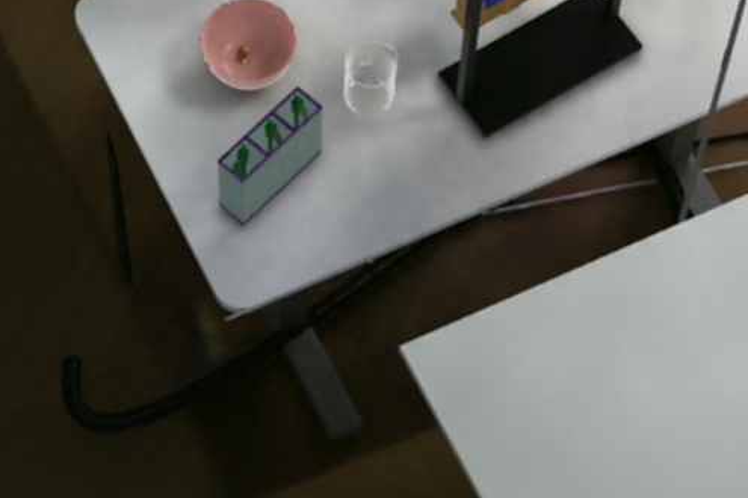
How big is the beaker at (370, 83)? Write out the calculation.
Actual size ≈ 11.8 cm
Edges: (370, 40), (370, 115)
Size in the image = 115 - 40 = 75 px
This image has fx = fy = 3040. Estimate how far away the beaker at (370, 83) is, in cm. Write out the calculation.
Distance = focal length · actual size / size in the image = 3040 · 11.8 / 75 = 478.3 cm
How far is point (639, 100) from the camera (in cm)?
460.9
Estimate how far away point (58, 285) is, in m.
5.334
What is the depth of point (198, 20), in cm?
469.5
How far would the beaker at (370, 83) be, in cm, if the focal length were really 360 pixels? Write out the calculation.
Distance = focal length · actual size / size in the image = 360 · 11.8 / 75 = 56.6 cm
